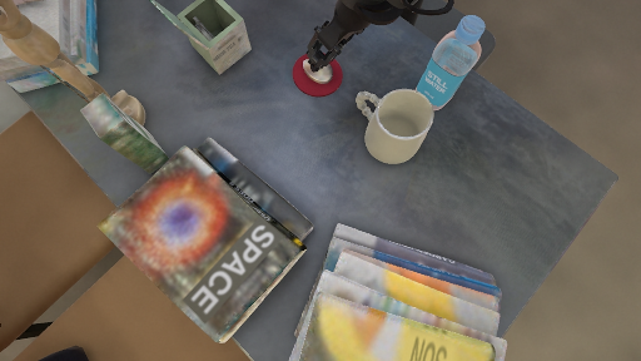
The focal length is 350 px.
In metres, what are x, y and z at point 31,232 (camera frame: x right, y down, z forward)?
(-0.683, 0.123, 0.829)

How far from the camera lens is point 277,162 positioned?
1.843ft

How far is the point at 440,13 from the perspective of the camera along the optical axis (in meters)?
0.293

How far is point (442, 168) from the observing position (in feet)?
1.834

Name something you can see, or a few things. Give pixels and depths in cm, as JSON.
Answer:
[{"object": "book", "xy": [178, 217], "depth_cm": 48.6}, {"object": "cream mug", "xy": [398, 107], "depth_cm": 55.2}, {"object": "wooden figure mannequin", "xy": [40, 41], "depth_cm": 38.7}]

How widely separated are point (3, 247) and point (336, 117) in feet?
2.770

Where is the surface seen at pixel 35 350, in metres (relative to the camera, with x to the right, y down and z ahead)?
(-0.613, 0.365, 0.754)

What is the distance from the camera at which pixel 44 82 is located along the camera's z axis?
59.2cm

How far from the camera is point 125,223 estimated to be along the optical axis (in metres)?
0.482

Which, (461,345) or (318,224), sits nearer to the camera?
(461,345)

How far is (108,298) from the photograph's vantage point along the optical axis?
2.573 ft

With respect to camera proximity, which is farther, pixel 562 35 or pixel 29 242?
pixel 562 35

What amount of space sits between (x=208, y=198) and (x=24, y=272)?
631 millimetres

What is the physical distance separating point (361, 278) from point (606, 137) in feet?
4.852

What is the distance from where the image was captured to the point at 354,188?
54.9 cm

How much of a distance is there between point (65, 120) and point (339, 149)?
45.9cm

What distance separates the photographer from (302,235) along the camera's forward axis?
505 mm

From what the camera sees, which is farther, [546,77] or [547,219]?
[546,77]
